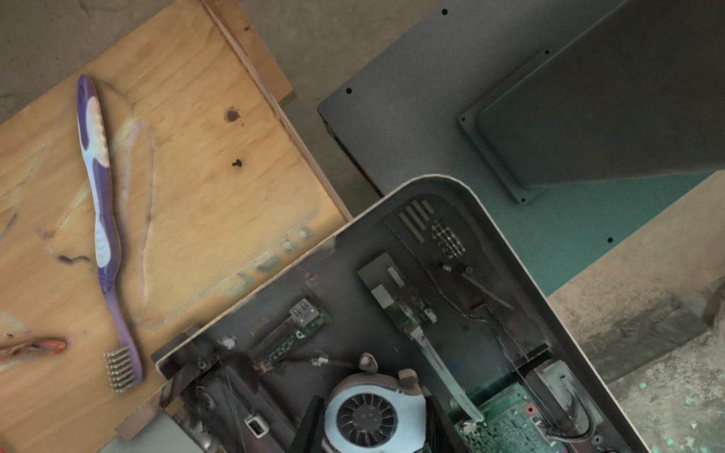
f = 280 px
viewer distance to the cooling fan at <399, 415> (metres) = 0.157
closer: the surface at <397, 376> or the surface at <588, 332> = surface at <397, 376>
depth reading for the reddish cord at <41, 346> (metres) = 0.173
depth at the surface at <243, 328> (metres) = 0.176
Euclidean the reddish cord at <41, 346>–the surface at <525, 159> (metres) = 0.524
